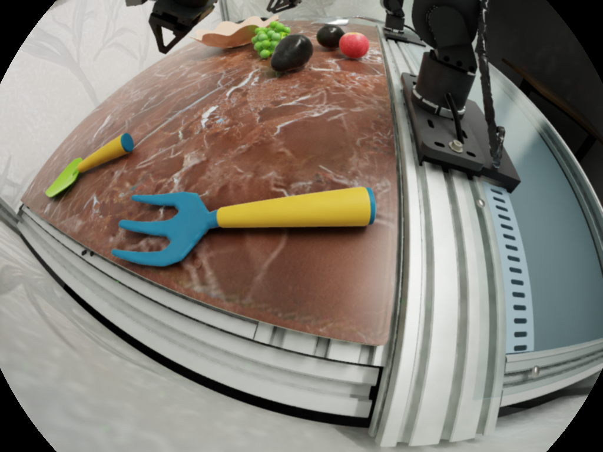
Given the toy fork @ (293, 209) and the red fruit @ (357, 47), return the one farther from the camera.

the red fruit

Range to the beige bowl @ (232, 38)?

16 inches

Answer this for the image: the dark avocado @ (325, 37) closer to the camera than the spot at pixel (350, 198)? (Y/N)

N

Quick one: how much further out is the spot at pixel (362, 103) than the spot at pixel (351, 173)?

3 inches

